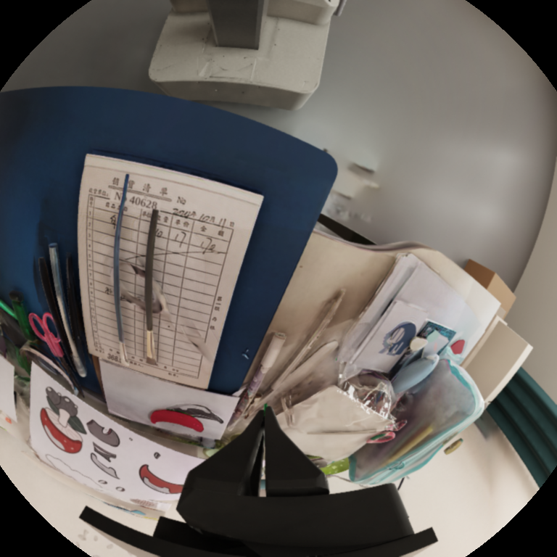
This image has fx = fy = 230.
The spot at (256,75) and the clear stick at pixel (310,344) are 0.671 meters apart.
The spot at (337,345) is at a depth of 0.196 meters.
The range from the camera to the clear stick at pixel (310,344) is 0.187 meters.
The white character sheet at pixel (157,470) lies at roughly 0.157 meters from the camera.
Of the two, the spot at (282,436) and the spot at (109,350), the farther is the spot at (109,350).
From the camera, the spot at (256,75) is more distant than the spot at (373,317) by 0.270 meters.
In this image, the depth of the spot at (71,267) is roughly 0.132 meters.
